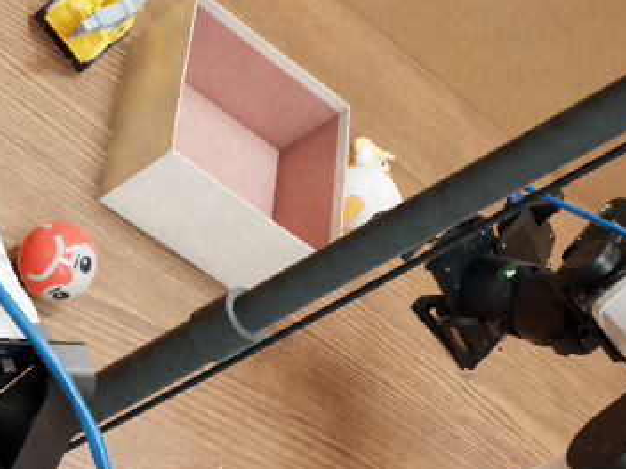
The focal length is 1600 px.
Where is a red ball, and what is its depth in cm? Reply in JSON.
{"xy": [56, 246], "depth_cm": 115.9}
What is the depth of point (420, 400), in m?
1.479
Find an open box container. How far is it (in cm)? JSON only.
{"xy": [207, 169], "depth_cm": 140.4}
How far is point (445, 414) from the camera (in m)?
1.496
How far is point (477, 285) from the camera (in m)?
1.223
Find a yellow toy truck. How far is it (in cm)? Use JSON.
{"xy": [86, 32], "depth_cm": 126.1}
